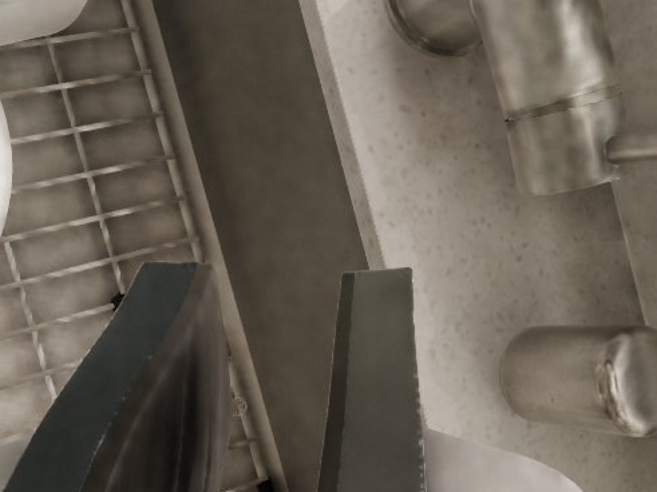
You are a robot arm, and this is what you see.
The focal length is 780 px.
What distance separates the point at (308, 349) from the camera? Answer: 42.6 centimetres.
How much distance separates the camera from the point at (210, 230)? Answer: 50.8 centimetres.
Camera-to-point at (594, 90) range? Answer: 25.9 centimetres.
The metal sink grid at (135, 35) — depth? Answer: 50.1 centimetres.
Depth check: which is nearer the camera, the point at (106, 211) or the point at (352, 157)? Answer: The point at (352, 157).
